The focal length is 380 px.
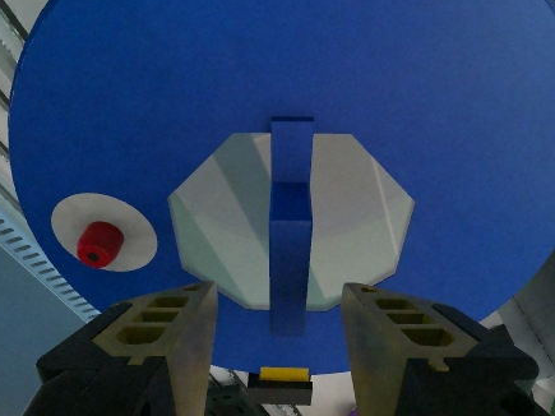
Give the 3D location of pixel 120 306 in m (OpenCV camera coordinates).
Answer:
(-0.044, 0.028, 0.105)

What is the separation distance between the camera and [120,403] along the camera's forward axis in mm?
61

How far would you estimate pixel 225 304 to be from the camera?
0.186 metres

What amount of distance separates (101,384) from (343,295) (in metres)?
0.090

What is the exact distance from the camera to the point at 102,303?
18.7 cm

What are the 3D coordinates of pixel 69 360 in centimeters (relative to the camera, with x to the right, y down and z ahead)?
(-4.2, 3.1, 7.4)

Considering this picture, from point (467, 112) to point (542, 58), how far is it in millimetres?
23

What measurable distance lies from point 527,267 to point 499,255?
0.016m

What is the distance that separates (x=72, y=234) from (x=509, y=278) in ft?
0.630

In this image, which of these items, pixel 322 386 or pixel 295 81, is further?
pixel 322 386

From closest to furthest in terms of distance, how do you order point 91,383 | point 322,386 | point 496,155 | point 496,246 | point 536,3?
point 91,383
point 536,3
point 496,155
point 496,246
point 322,386

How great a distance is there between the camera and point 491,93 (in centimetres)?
12.1

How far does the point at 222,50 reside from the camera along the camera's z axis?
0.375 ft

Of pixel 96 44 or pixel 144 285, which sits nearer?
pixel 96 44

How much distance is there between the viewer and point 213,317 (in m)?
0.132

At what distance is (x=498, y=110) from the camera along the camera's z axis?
12.4cm

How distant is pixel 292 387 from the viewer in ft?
0.729

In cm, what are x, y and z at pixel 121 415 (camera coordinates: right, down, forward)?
(-2.5, 3.3, 5.9)

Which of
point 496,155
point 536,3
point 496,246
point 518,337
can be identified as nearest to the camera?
point 536,3

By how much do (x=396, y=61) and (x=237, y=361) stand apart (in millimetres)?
177

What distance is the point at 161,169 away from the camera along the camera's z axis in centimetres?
13.9

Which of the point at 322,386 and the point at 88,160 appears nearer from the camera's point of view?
the point at 88,160

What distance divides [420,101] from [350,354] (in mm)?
86
